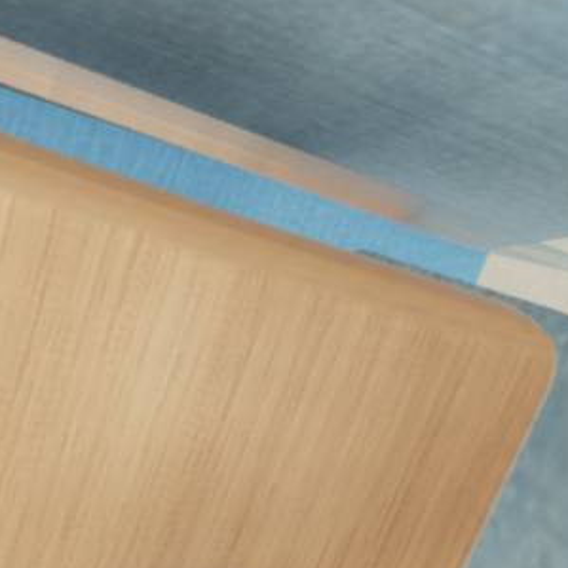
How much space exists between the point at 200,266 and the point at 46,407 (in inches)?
1.46

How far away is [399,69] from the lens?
0.19 meters

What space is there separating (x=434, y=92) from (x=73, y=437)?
165 millimetres

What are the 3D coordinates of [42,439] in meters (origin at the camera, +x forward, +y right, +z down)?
(0.089, -0.044, 0.028)

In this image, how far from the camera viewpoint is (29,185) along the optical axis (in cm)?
8.0

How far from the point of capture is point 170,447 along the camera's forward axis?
3.96 inches

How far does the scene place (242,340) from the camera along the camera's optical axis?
10.2cm

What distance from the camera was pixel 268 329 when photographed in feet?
0.34

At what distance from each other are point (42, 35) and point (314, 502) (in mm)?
179

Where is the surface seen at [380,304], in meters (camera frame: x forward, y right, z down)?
(0.114, 0.017, 0.004)

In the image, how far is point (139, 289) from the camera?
91 millimetres

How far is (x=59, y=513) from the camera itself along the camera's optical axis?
0.09 metres

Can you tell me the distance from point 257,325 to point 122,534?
0.05m

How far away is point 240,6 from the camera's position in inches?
6.28

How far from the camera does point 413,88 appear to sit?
7.73 inches

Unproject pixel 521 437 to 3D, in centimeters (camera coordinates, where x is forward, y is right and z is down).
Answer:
(14.0, 5.2, 3.6)
